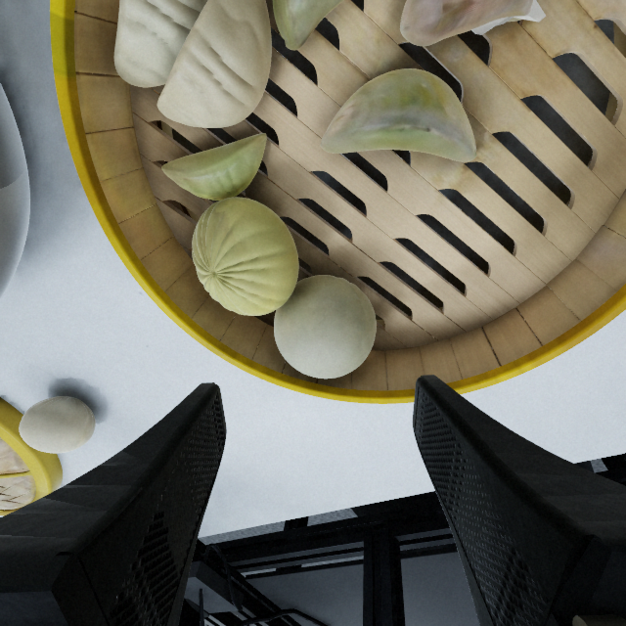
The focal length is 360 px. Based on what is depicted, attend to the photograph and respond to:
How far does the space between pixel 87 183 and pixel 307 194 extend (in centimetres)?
8.7

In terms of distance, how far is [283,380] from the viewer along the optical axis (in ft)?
0.565

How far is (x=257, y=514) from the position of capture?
0.364 metres

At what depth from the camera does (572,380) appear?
0.229 metres

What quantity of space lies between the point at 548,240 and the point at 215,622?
657 mm

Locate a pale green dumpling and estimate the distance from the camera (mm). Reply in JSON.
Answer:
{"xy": [442, 130], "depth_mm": 120}

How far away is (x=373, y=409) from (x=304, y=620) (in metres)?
0.481

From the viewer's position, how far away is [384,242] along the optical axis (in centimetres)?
17.0

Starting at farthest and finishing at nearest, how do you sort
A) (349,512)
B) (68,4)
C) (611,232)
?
(349,512) → (611,232) → (68,4)

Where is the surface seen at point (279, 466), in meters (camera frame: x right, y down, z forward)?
(-0.030, 0.136, 0.316)

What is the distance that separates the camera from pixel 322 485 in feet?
1.060

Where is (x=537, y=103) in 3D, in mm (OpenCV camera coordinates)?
(98, -92, 156)

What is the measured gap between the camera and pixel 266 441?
30.1 cm

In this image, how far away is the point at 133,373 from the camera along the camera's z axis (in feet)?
0.913

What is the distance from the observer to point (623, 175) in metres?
0.143

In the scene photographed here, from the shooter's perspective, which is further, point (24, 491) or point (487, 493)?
point (24, 491)

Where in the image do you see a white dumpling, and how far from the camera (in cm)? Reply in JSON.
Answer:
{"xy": [207, 64], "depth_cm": 11.8}

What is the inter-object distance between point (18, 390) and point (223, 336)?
256 millimetres

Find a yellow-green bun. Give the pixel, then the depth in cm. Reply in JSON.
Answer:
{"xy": [253, 247], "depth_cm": 14.1}

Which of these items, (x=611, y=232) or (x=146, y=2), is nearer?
(x=146, y=2)
